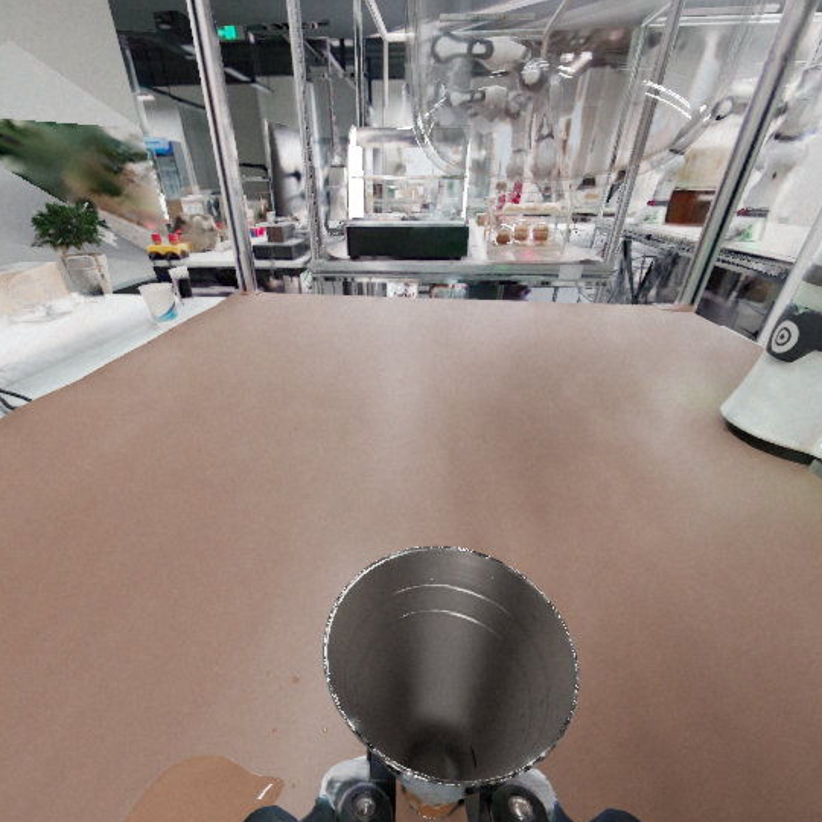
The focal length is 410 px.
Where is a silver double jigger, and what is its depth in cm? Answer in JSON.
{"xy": [401, 685], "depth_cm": 10.7}
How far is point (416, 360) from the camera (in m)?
0.742
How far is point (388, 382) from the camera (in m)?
0.657
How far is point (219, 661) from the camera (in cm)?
27.4
